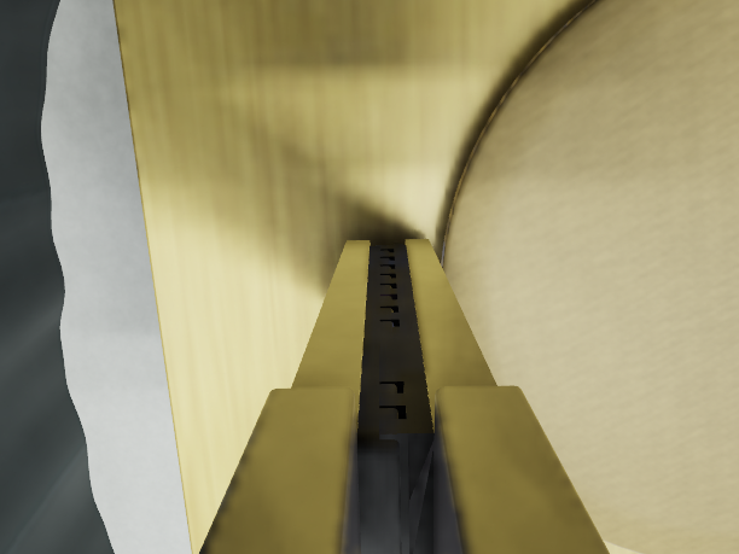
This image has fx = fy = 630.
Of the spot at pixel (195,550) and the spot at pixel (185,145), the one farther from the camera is the spot at pixel (195,550).
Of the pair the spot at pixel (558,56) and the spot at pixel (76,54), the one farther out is the spot at pixel (76,54).
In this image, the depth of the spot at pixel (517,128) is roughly 8.8 centimetres.
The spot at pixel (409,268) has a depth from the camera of 8.2 centimetres.
